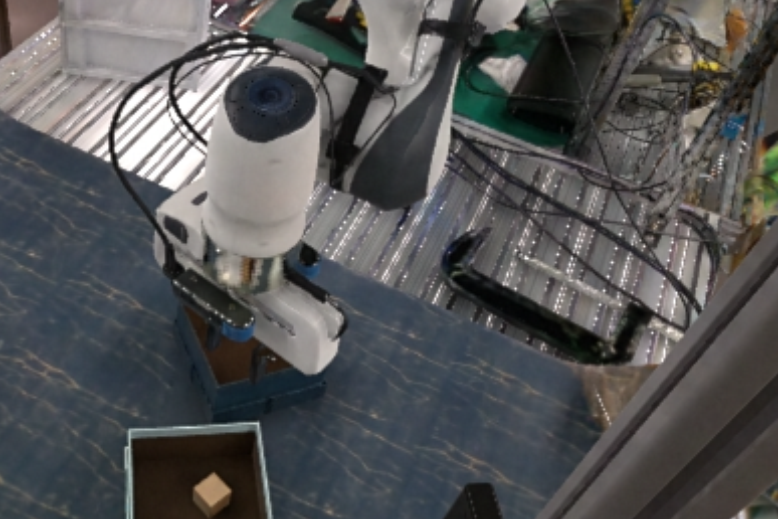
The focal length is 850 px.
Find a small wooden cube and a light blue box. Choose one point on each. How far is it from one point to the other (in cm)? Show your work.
Small wooden cube: at (212, 503), depth ≈ 92.8 cm
Light blue box: at (157, 487), depth ≈ 96.5 cm
Offset across the image ≈ 6.4 cm
Depth offset = 96.5 - 92.8 = 3.7 cm
Straight-line distance = √(offset across the image² + depth offset²) = √(6.4² + 3.7²) = 7.4 cm
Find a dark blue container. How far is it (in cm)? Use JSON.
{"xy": [193, 377], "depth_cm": 105.1}
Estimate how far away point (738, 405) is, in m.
0.20
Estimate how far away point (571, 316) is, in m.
1.24
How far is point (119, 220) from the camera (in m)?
1.24
